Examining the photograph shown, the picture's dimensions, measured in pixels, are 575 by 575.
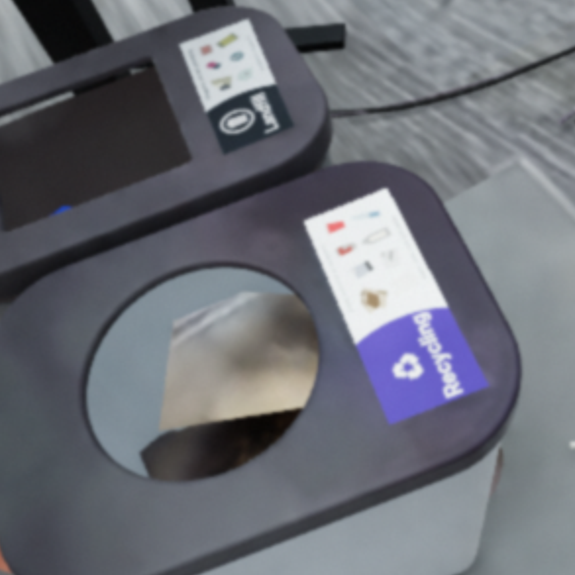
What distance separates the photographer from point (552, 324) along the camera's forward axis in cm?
107.9

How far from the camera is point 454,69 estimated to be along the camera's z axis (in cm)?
146.7

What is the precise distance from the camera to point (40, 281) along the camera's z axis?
2.061 ft

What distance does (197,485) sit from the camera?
482 mm

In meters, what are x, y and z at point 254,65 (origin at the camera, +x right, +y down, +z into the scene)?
(-0.030, -0.222, 0.743)

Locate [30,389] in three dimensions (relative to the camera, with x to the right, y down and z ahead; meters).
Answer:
(-0.201, 0.083, 0.565)

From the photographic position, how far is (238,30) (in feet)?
2.597

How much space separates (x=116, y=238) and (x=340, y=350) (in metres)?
0.242

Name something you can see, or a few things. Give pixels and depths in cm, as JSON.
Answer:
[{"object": "landfill waste bin", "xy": [93, 148], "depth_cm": 89.4}, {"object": "recycling bin", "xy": [71, 454], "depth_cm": 52.2}]

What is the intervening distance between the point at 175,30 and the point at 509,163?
714 mm

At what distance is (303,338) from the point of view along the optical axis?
0.671 m

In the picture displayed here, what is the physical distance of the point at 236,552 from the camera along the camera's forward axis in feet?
1.510

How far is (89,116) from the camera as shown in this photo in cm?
87.1

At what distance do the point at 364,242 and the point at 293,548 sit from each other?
0.818 feet
